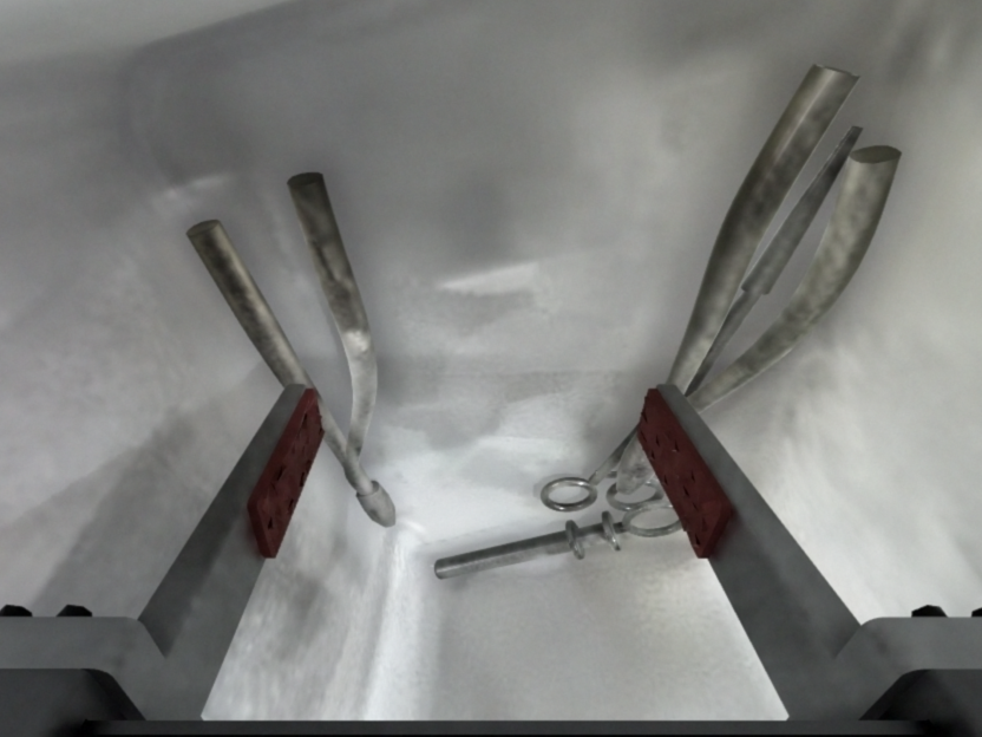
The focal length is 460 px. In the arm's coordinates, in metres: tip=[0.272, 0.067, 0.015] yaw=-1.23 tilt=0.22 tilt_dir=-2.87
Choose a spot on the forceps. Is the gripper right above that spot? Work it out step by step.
Forceps: pixel (269, 341)
Spot straight below the gripper: (479, 341)
Error right in the picture: about -0.061 m
Error up in the picture: about 0.008 m
Picture right, in the arm's axes = (cos(yaw), sin(yaw)) = (cos(-1.23), sin(-1.23)) = (0.334, -0.942)
Picture up, in the arm's axes = (-sin(yaw), cos(yaw)) = (0.942, 0.334)
Move = error right * picture right + error up * picture up = -0.061 * (0.334, -0.942) + 0.008 * (0.942, 0.334) = (-0.013, 0.060) m
New position = tip + move = (0.272, 0.067) + (-0.013, 0.060) = (0.259, 0.127) m
Distance to move = sqrt((-0.013)^2 + 0.060^2) = 0.061 m
Lined up (within 0.02 m)? 0.061 >= 0.02, so no
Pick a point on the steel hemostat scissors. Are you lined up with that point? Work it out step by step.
Steel hemostat scissors: pixel (757, 276)
Spot straight below the gripper: (479, 341)
Error right in the picture: about 0.074 m
Error up in the picture: about 0.028 m
Picture right, in the arm's axes = (cos(yaw), sin(yaw)) = (cos(-1.23), sin(-1.23)) = (0.334, -0.942)
Picture up, in the arm's axes = (-sin(yaw), cos(yaw)) = (0.942, 0.334)
Move = error right * picture right + error up * picture up = 0.074 * (0.334, -0.942) + 0.028 * (0.942, 0.334) = (0.051, -0.060) m
New position = tip + move = (0.272, 0.067) + (0.051, -0.060) = (0.323, 0.007) m
Distance to move = sqrt(0.051^2 + (-0.060)^2) = 0.079 m
Lined up (within 0.02 m)? 0.079 >= 0.02, so no
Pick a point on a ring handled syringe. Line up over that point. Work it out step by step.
Ring handled syringe: pixel (505, 553)
Spot straight below the gripper: (479, 341)
Error right in the picture: about 0.017 m
Error up in the picture: about -0.128 m
Picture right, in the arm's axes = (cos(yaw), sin(yaw)) = (cos(-1.23), sin(-1.23)) = (0.334, -0.942)
Picture up, in the arm's axes = (-sin(yaw), cos(yaw)) = (0.942, 0.334)
Move = error right * picture right + error up * picture up = 0.017 * (0.334, -0.942) + (-0.128) * (0.942, 0.334) = (-0.115, -0.059) m
New position = tip + move = (0.272, 0.067) + (-0.115, -0.059) = (0.157, 0.008) m
Distance to move = sqrt((-0.115)^2 + (-0.059)^2) = 0.129 m
Lined up to begin with (within 0.02 m)? 0.129 >= 0.02, so no
